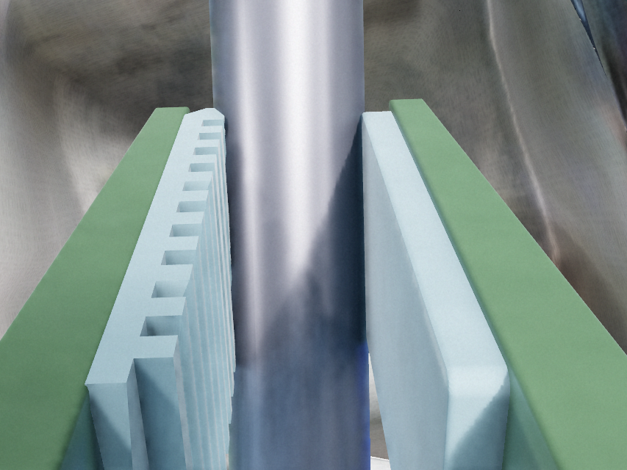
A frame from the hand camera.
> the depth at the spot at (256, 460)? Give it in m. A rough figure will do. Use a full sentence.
In this image, the depth of the spot at (256, 460) is roughly 0.08 meters.
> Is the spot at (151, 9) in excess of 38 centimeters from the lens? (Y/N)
Y.
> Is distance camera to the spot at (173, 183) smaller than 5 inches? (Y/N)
Y.
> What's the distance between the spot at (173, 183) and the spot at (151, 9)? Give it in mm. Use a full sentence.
The vector from the spot at (173, 183) to the spot at (151, 9) has a length of 543 millimeters.
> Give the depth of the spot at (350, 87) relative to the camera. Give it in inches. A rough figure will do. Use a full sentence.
Relative to the camera, the spot at (350, 87) sits at a depth of 3 inches.
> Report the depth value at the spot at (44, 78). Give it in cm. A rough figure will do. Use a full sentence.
The spot at (44, 78) appears at a camera distance of 61 centimeters.
